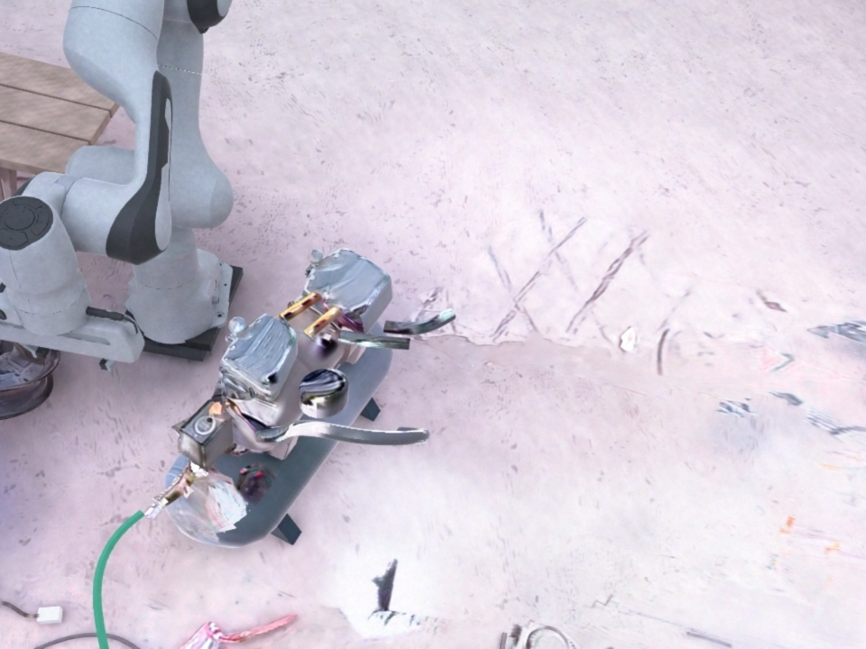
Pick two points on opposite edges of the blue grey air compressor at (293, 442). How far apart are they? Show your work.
True span ≈ 49.8 cm
Edge pixels: (236, 547), (387, 274)
Span in the image = √((387 − 236)² + (547 − 274)²) = 312 px
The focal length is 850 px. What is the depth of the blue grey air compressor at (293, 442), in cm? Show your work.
Distance from the camera = focal length × true span / span in the image = 850 × 49.8 / 312 = 135.7 cm
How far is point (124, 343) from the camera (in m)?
1.16
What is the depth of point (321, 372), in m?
1.25
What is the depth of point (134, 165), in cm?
111.0
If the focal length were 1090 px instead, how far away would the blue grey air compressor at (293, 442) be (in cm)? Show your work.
Distance from the camera = focal length × true span / span in the image = 1090 × 49.8 / 312 = 174.0 cm
